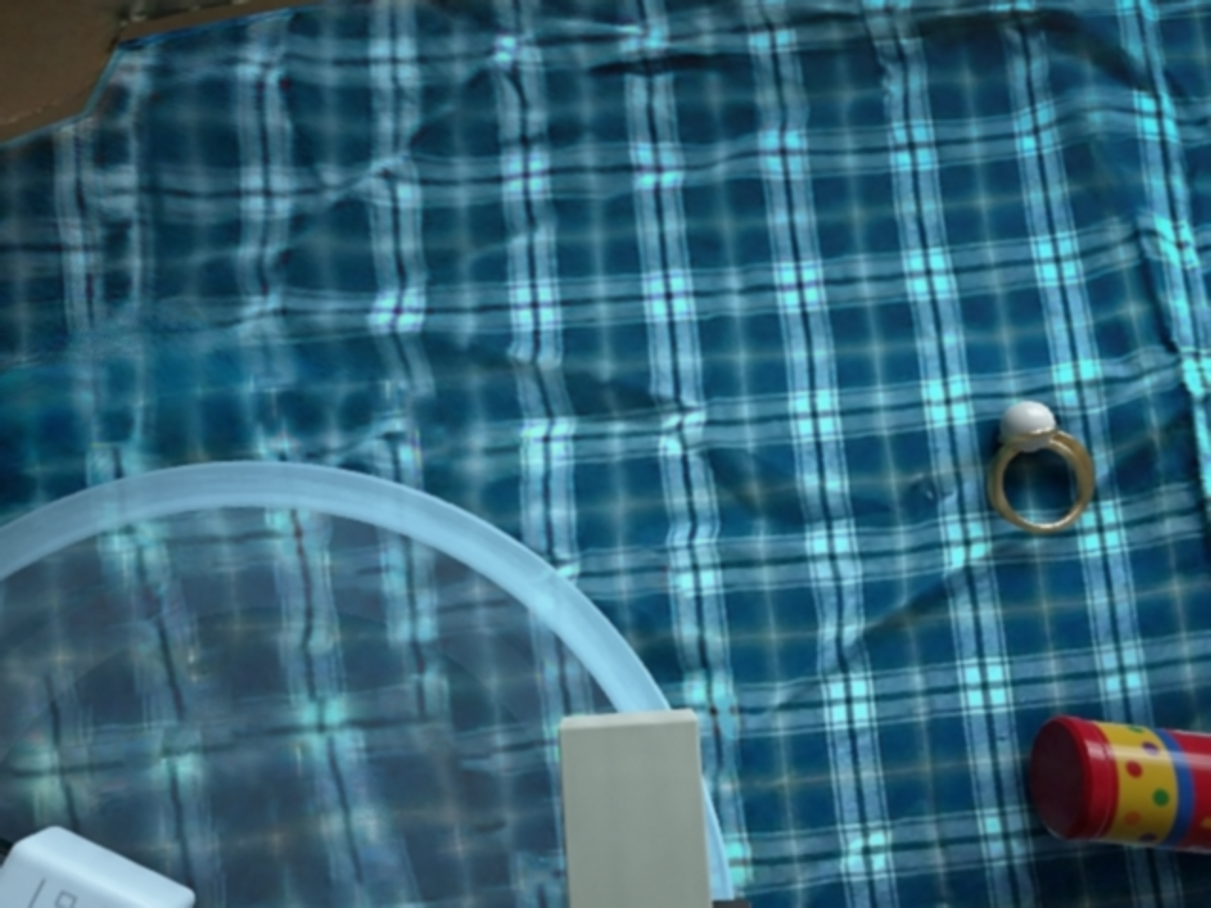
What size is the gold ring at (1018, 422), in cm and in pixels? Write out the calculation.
Physical span ≈ 3.0 cm
Edges: (1028, 531), (1055, 422)
Span in pixels = √((1055 - 1028)² + (531 - 422)²) = 112 px
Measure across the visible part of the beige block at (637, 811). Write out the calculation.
Physical span ≈ 2.8 cm
Edges: (562, 817), (705, 807)
Span in pixels = √((705 - 562)² + (817 - 807)²) = 143 px
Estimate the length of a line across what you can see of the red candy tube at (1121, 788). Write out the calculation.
Physical span ≈ 2.9 cm
Edges: (1116, 843), (1127, 724)
Span in pixels = √((1127 - 1116)² + (843 - 724)²) = 120 px
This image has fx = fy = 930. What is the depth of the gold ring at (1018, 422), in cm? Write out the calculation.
Distance from the camera = focal length × physical span / span in pixels = 930 × 3.0 / 112 = 24.9 cm
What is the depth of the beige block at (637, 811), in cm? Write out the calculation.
Distance from the camera = focal length × physical span / span in pixels = 930 × 2.8 / 143 = 18.2 cm
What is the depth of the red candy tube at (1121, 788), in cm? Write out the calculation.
Distance from the camera = focal length × physical span / span in pixels = 930 × 2.9 / 120 = 22.5 cm
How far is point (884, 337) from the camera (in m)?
0.266
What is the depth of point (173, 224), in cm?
26.3
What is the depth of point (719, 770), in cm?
24.8
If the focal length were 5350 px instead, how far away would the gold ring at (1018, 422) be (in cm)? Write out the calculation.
Distance from the camera = focal length × physical span / span in pixels = 5350 × 3.0 / 112 = 143.3 cm
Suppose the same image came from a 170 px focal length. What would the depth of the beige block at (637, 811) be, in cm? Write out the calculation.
Distance from the camera = focal length × physical span / span in pixels = 170 × 2.8 / 143 = 3.3 cm
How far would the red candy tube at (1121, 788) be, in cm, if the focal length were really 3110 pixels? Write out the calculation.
Distance from the camera = focal length × physical span / span in pixels = 3110 × 2.9 / 120 = 75.2 cm
